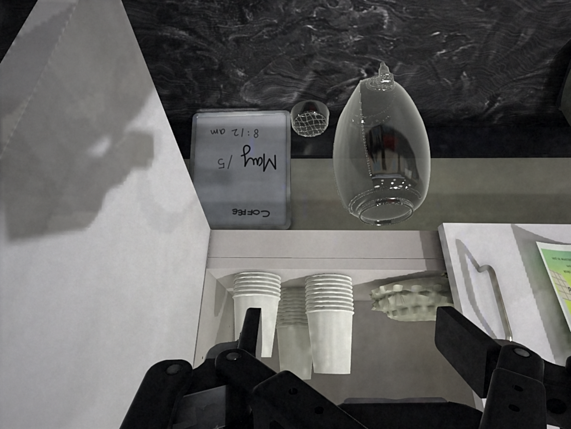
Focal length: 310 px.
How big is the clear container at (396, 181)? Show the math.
Physical span ≈ 36.2 cm
Opposite edges: (375, 76), (386, 225)
Span in pixels = √((386 − 375)² + (225 − 76)²) = 149 px
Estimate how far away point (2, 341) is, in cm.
11.5
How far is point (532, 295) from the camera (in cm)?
44.2
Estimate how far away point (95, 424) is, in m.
0.183
